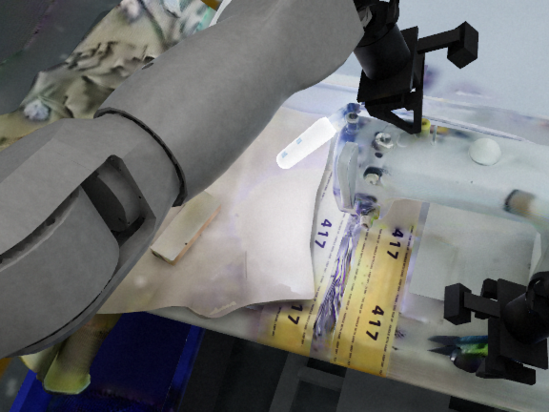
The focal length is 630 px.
Question: Pixel <137, 357> and the thread snips at <469, 354>: distance?
Answer: About 80.9 cm, straight-line.

Question: The thread snips at <469, 354> — depth?
Answer: Depth: 86.5 cm.

Question: Checking: how far is pixel <493, 224> from pixel <360, 90>?
Answer: 39.5 cm or so.

Question: Tell me how far it is between pixel <534, 356> and pixel <100, 357>.
Answer: Straight line: 99.1 cm.

Question: camera to pixel <360, 90> longer than camera to pixel <100, 357>?
Answer: no

